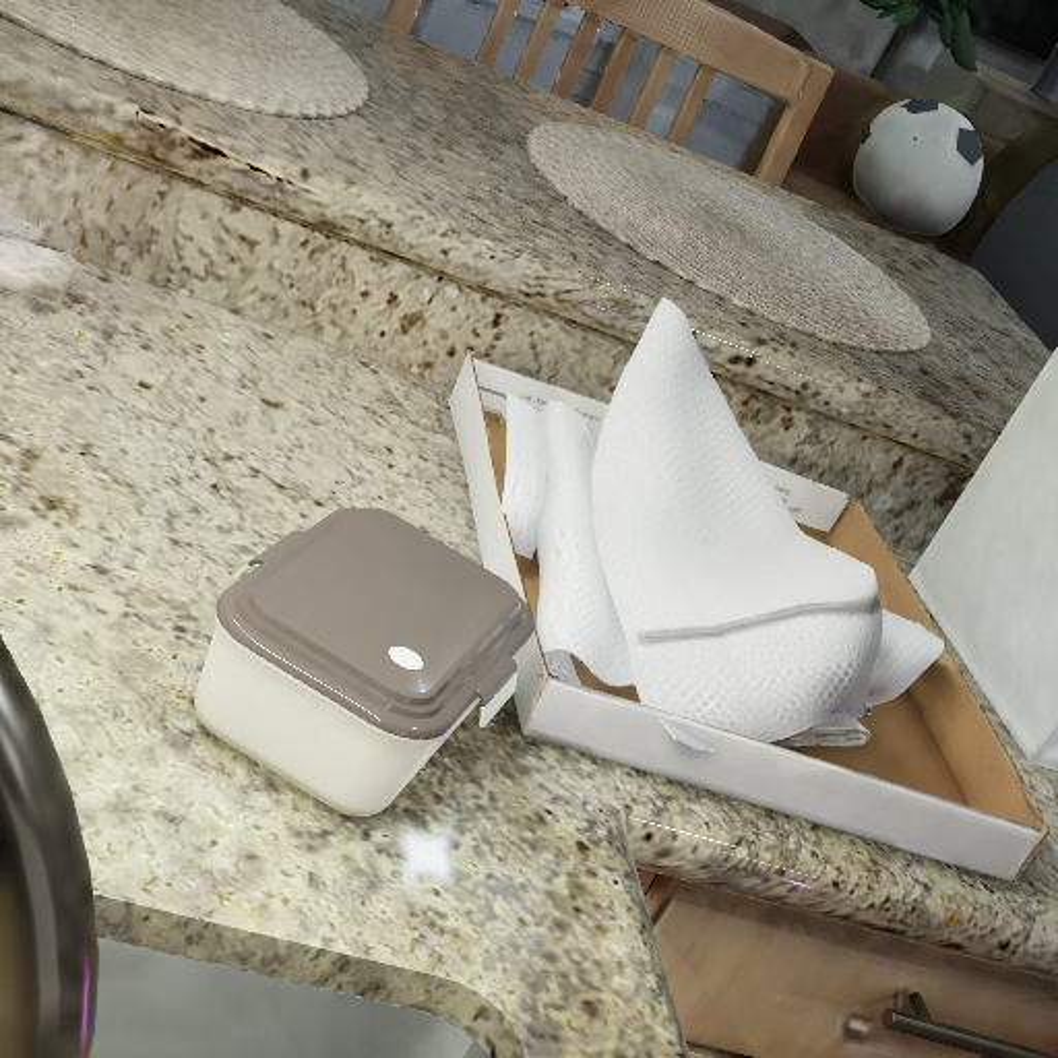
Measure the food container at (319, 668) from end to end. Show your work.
Actual size ≈ 12.6 cm
Opposite edges: (236, 580), (461, 720)
Apparent size = √((461 − 236)² + (720 − 580)²) = 265 px
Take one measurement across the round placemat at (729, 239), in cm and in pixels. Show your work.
Actual size ≈ 37.7 cm
Opposite edges: (529, 132), (925, 345)
Apparent size = √((925 − 529)² + (345 − 132)²) = 450 px
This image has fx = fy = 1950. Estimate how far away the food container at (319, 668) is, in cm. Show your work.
Depth = focal length × actual size ÷ apparent size = 1950 × 12.6 ÷ 265 = 92.7 cm
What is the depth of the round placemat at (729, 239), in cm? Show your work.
Depth = focal length × actual size ÷ apparent size = 1950 × 37.7 ÷ 450 = 163.4 cm
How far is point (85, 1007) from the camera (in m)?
0.336
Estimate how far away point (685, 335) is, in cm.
128.6
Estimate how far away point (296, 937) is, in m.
0.831
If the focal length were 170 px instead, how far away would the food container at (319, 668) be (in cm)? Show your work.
Depth = focal length × actual size ÷ apparent size = 170 × 12.6 ÷ 265 = 8.1 cm
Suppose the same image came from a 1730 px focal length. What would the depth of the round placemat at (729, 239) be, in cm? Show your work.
Depth = focal length × actual size ÷ apparent size = 1730 × 37.7 ÷ 450 = 144.9 cm
